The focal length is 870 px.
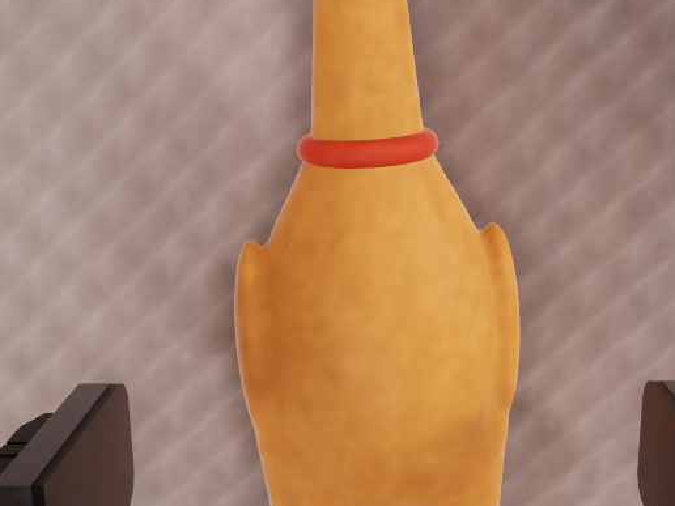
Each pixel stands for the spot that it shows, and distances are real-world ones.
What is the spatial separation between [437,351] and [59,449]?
0.059 m

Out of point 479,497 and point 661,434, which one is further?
point 479,497

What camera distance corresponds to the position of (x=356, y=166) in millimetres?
139

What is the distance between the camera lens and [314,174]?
14.3cm

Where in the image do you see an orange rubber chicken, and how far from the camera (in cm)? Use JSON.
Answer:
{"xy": [352, 337], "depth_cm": 13.8}

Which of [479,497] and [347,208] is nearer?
[347,208]

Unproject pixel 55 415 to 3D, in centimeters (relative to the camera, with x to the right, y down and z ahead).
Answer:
(-4.2, 2.4, 13.0)

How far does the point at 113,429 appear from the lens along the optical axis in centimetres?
13.8

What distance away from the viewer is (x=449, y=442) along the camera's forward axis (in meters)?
0.147

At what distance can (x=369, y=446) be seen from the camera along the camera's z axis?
144 millimetres

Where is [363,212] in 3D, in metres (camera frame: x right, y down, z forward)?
(0.004, -0.006, 0.139)

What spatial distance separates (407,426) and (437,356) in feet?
0.042

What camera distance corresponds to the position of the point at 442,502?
158mm

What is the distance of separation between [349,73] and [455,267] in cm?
3.6

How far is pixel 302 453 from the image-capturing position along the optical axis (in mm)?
150

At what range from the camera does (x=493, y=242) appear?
5.91 inches

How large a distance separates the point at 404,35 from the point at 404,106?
0.011 meters
